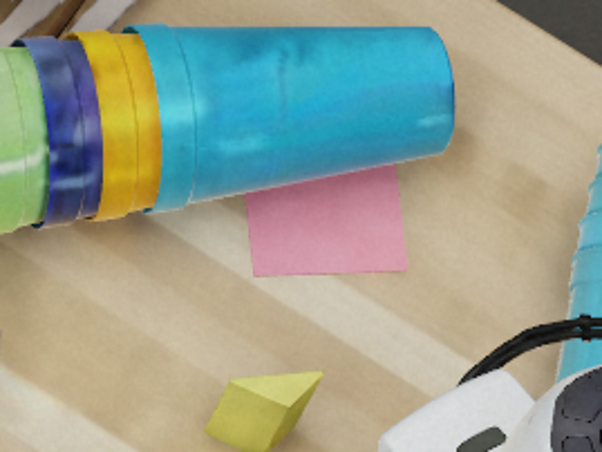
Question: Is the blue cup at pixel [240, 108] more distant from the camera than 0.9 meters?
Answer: Yes.

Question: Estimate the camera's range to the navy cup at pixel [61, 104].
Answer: 1.97 meters.

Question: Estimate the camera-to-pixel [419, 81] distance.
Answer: 2.03 meters.

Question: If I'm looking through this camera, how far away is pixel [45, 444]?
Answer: 2.01 meters.

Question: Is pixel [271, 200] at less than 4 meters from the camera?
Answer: Yes.

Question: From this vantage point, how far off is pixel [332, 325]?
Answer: 2.05 meters.

